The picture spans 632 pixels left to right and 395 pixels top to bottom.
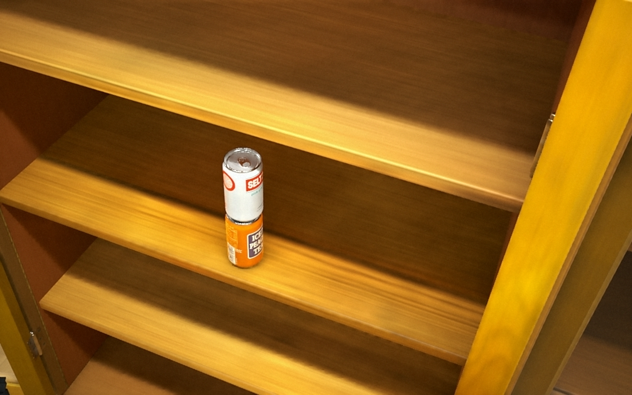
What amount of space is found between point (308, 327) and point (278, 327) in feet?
0.205

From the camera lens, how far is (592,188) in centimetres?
63.2

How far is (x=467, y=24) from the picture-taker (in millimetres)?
1078

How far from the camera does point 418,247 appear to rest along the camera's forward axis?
1143 mm

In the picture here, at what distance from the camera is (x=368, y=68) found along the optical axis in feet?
3.170

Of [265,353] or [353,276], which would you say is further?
[265,353]

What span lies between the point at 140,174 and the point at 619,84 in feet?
2.950

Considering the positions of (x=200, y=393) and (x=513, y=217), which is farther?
(x=200, y=393)

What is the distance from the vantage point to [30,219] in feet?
4.280

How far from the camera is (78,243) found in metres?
1.483

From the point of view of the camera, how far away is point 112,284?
1452 mm

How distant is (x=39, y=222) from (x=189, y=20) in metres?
0.559

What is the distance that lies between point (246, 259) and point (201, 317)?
1.256ft

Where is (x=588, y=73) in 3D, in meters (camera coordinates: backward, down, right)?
(-0.567, -0.104, 0.230)

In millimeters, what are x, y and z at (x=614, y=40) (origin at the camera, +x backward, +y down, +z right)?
(-540, -126, 240)

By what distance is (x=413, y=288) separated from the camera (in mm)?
1076
